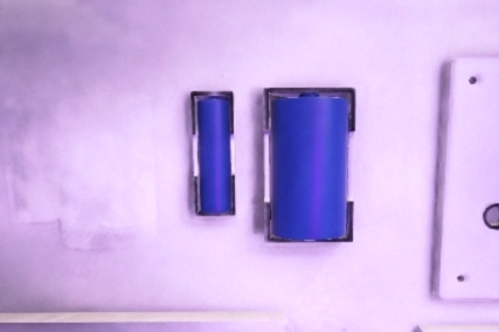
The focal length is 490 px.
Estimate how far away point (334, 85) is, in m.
0.225
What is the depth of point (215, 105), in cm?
21.2
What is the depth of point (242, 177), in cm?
23.2
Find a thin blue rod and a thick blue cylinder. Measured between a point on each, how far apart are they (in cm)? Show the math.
Thin blue rod: pixel (212, 136), depth ~ 21.4 cm
Thick blue cylinder: pixel (312, 170), depth ~ 19.8 cm
Gap across the image ~ 4.6 cm
Depth gap = 21.4 - 19.8 = 1.6 cm
Distance = sqrt(gap across the image**2 + depth gap**2) = sqrt(4.6**2 + 1.6**2) = 4.9 cm
